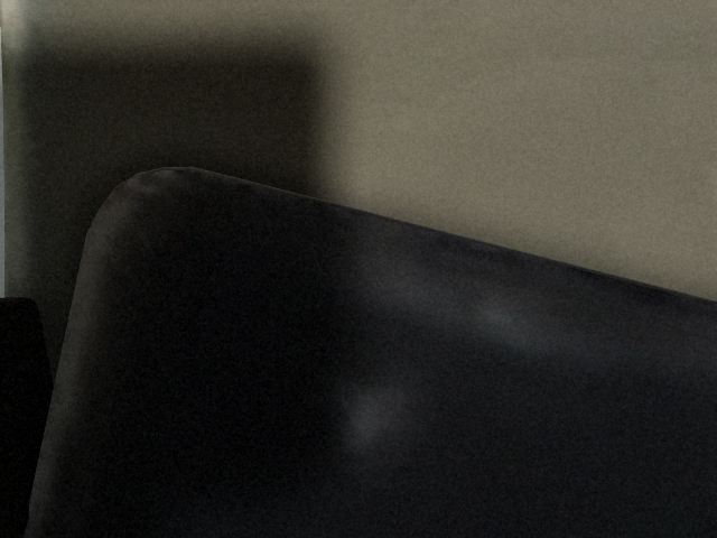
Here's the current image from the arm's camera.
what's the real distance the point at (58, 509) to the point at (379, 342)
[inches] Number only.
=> 1.3
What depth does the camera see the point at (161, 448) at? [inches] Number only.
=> 2.7
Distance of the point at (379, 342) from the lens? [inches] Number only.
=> 2.7
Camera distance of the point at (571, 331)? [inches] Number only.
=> 2.7
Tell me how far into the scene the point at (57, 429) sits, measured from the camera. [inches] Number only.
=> 2.7
